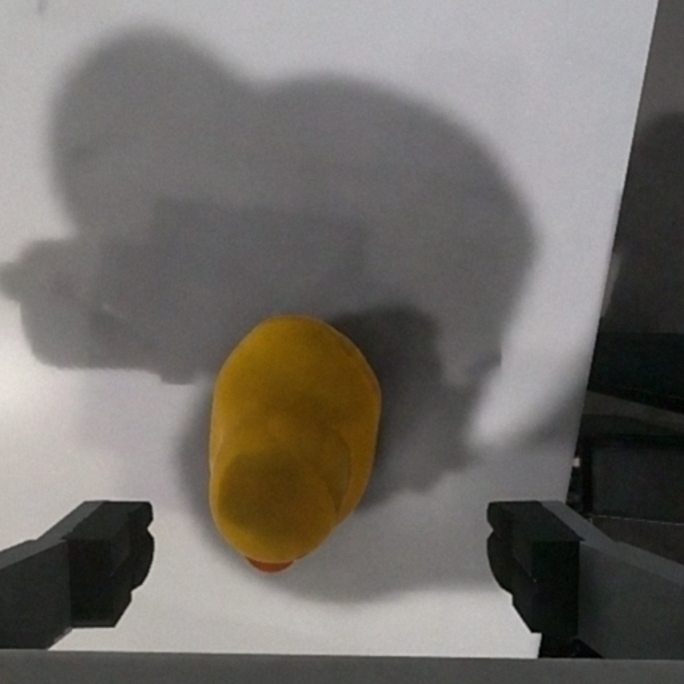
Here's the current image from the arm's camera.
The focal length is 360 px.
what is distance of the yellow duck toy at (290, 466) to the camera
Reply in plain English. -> From the lens, the yellow duck toy at (290, 466) is about 10.2 cm away.
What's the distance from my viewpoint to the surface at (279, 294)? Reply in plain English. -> The depth at the surface at (279, 294) is 16.3 cm.
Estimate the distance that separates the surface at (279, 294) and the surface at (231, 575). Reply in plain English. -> The surface at (279, 294) and the surface at (231, 575) sit about 13.3 cm from each other.
